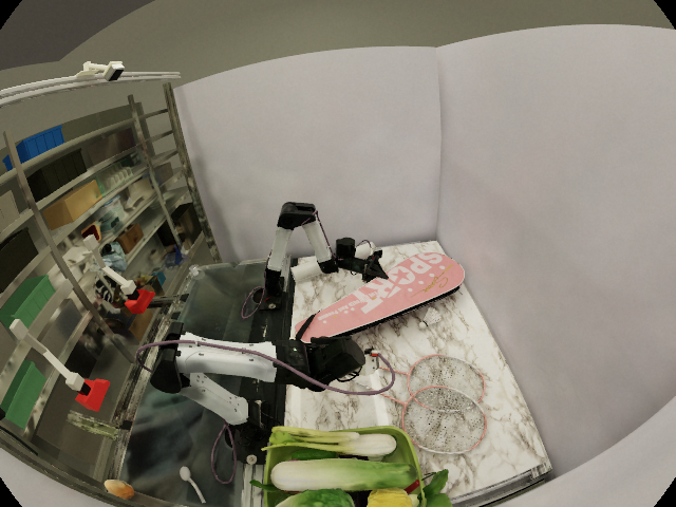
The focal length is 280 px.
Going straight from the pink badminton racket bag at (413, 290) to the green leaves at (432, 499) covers 66.2 centimeters.
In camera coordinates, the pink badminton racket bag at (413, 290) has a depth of 93.6 centimeters.
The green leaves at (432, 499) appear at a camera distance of 40.7 centimeters.
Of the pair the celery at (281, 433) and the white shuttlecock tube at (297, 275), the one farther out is the white shuttlecock tube.
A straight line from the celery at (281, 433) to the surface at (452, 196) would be 106.2 centimeters long.
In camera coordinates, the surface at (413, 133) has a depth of 110.3 centimeters.
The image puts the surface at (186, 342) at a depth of 41.4 centimeters.
